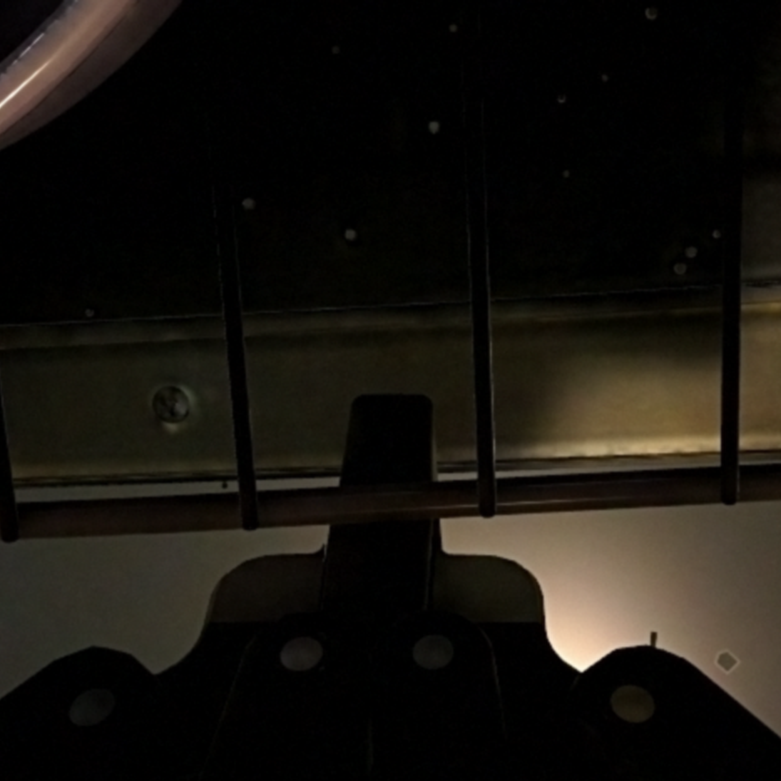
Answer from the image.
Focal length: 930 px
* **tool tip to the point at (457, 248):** 49mm
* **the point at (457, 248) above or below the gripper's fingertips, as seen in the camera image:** above
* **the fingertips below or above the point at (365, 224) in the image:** below
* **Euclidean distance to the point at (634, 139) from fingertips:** 73mm
